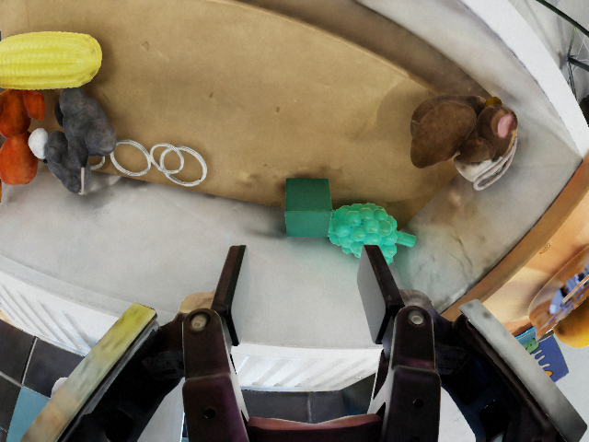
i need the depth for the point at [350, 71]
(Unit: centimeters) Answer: 11.3
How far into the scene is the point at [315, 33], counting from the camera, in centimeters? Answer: 9.7
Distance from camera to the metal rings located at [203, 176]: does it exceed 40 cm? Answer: No
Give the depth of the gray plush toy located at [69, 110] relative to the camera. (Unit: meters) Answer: 0.095
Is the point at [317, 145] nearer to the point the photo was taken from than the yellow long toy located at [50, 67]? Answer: No
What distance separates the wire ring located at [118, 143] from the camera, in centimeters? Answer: 13.7
